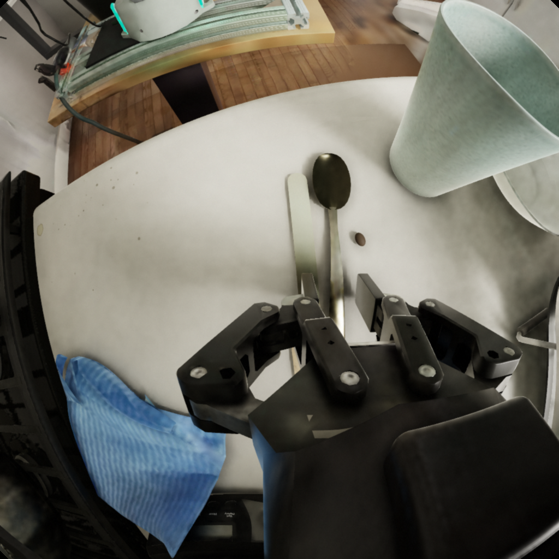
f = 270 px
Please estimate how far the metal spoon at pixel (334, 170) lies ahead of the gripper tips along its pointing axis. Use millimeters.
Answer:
~44 millimeters
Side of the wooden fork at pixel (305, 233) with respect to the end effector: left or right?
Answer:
left
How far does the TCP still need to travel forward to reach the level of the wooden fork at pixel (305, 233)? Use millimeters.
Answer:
~23 millimeters
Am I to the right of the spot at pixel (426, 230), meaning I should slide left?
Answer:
no
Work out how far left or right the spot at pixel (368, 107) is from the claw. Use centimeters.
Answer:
3.9 centimeters right
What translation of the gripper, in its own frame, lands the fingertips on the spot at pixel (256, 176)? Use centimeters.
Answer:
5.3 centimeters left / 6.9 centimeters up / 4.5 centimeters forward
